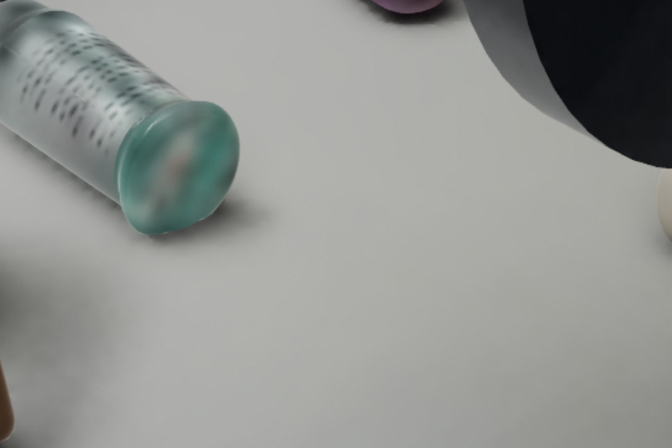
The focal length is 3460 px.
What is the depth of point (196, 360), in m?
1.04
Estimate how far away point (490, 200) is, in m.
1.12
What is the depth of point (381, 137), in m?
1.16
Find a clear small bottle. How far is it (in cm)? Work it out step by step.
Pixel: (16, 59)
Endpoints: (54, 160), (136, 58)
Apparent size = √((136 - 54)² + (160 - 58)²) = 131 px
Actual size ≈ 4.3 cm
Depth = focal length · actual size / apparent size = 3460 · 4.3 / 131 = 113.6 cm
